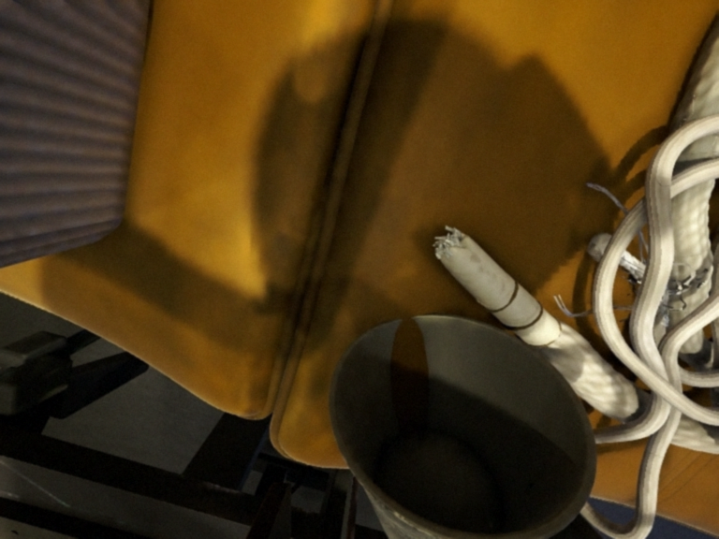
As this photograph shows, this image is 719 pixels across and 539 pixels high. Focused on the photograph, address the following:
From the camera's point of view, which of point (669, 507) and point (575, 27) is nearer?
point (575, 27)

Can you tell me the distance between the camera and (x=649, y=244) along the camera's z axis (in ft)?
0.311

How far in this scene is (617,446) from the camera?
0.507ft

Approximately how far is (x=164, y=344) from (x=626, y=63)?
218 mm

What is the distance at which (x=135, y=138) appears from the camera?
0.399 ft

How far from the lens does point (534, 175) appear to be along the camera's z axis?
10.3 centimetres

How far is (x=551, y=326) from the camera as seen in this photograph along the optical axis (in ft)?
0.358

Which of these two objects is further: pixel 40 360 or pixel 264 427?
pixel 264 427

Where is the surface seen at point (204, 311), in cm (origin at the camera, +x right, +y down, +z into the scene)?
(-6.6, 1.8, 12.1)

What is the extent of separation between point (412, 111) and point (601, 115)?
0.069m

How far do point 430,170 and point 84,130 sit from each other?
11.8 centimetres

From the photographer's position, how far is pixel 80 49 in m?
0.086

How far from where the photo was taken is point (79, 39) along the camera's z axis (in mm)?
85

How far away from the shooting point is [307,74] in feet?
0.321

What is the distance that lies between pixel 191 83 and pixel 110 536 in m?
0.270

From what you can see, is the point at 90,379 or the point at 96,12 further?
the point at 90,379

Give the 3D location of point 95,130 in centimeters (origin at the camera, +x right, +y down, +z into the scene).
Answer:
(-9.3, -4.9, 10.0)
